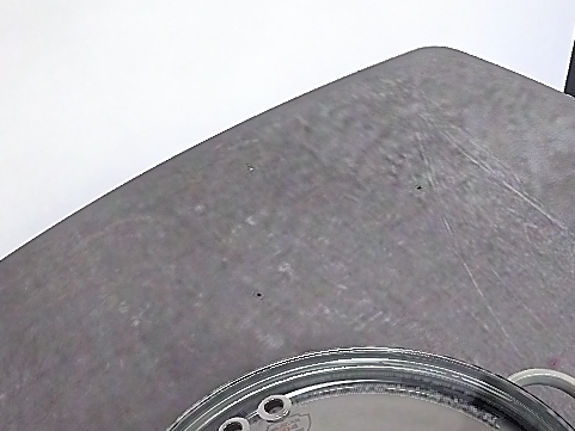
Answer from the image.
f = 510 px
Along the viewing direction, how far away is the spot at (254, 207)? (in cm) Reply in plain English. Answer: The spot at (254, 207) is at a depth of 56.5 cm.
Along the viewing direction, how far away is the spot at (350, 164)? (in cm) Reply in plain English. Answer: The spot at (350, 164) is at a depth of 60.5 cm.
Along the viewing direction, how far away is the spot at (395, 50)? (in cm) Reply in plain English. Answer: The spot at (395, 50) is at a depth of 84.5 cm.
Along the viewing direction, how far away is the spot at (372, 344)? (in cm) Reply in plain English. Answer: The spot at (372, 344) is at a depth of 40.6 cm.
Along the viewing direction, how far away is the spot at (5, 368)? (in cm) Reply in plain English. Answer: The spot at (5, 368) is at a depth of 44.0 cm.
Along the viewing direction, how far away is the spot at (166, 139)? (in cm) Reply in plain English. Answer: The spot at (166, 139) is at a depth of 66.2 cm.
